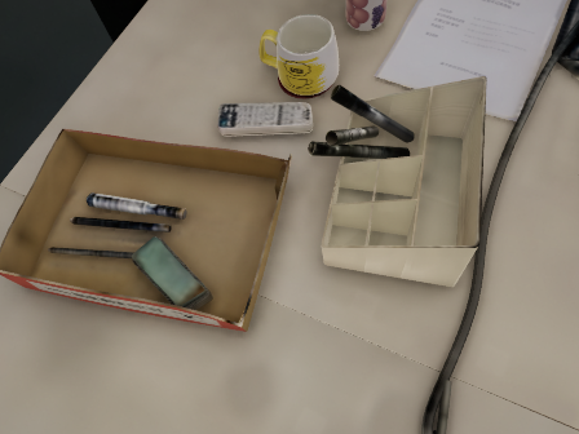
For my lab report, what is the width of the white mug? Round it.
9 centimeters
